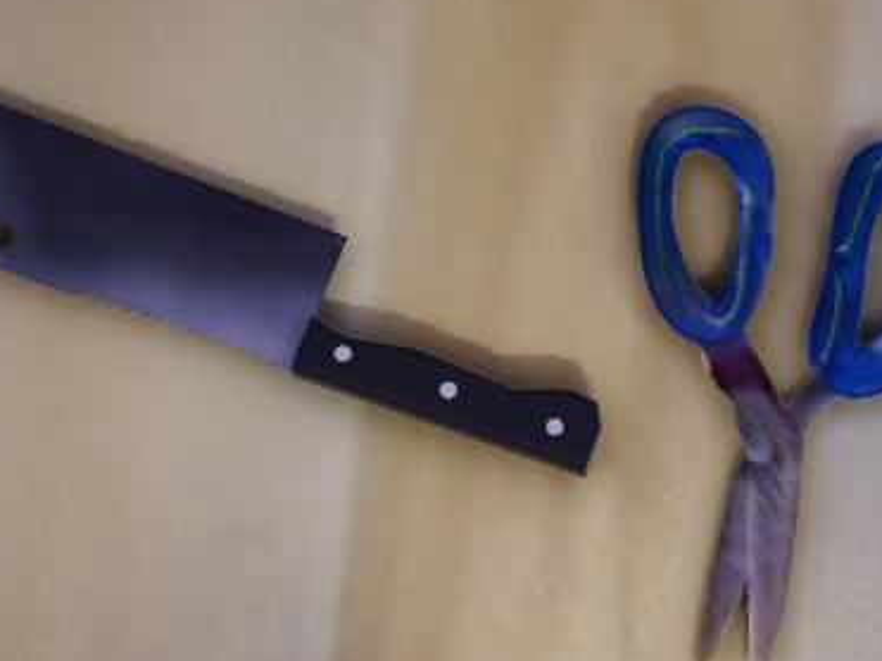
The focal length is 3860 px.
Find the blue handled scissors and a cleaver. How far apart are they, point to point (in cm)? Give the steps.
Blue handled scissors: pixel (740, 545), depth ≈ 122.8 cm
Cleaver: pixel (124, 229), depth ≈ 124.9 cm
Offset in the image plane ≈ 22.4 cm
Depth offset = 124.9 − 122.8 = 2.1 cm
Distance = √(offset in the image plane² + depth offset²) = √(22.4² + 2.1²) = 22.5 cm
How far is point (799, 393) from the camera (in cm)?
124.5
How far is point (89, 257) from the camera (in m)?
1.25
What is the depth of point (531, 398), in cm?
123.0
